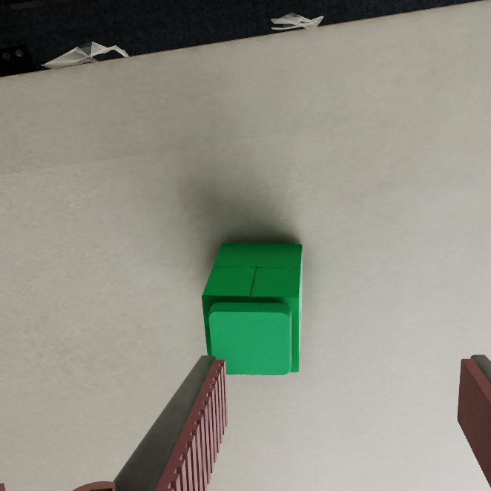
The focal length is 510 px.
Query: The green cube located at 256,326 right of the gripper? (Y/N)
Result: N
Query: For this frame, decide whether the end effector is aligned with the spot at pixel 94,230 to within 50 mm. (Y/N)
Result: N
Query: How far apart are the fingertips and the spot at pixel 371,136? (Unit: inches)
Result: Approximately 3.3 in
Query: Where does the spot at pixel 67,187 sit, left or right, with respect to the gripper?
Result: Left
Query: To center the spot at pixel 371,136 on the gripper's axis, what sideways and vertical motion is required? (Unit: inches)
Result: Right by 0.5 in; up by 2.7 in
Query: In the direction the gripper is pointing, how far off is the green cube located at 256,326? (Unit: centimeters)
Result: Approximately 1.7 cm
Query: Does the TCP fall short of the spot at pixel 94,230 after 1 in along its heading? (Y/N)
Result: Y
